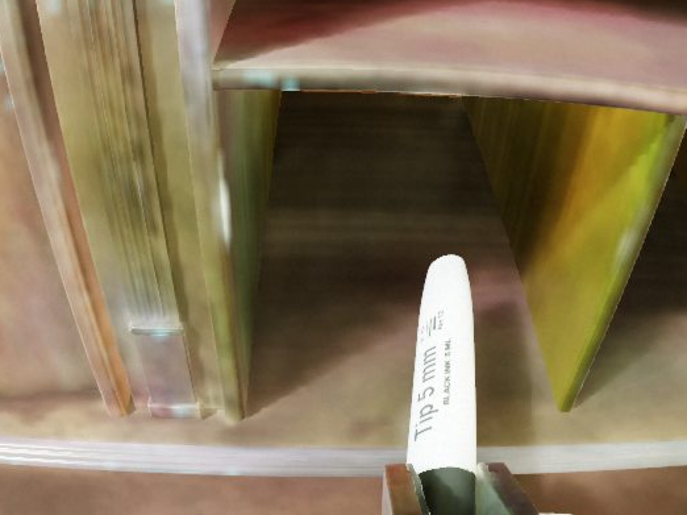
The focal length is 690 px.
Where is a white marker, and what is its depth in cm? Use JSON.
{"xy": [445, 315], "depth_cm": 20.9}
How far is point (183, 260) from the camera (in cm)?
18.9
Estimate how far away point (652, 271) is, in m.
0.30
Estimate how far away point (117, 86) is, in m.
0.15
